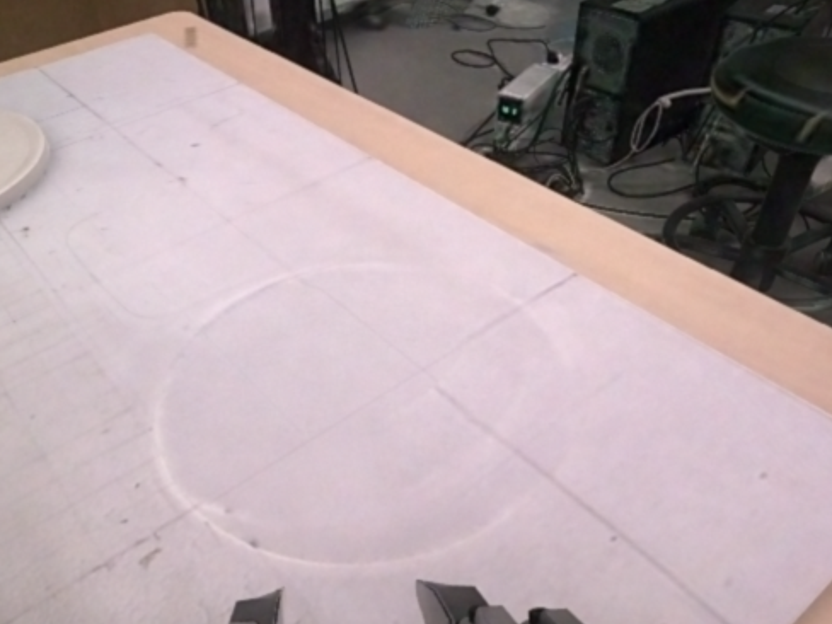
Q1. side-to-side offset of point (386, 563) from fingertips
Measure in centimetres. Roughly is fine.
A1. right by 2 cm

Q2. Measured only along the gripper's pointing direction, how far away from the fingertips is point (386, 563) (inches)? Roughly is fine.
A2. roughly 3 in

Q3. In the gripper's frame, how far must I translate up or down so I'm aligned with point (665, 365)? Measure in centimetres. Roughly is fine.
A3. up by 7 cm

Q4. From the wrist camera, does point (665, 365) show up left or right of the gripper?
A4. right

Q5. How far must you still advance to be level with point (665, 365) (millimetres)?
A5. roughly 141 mm

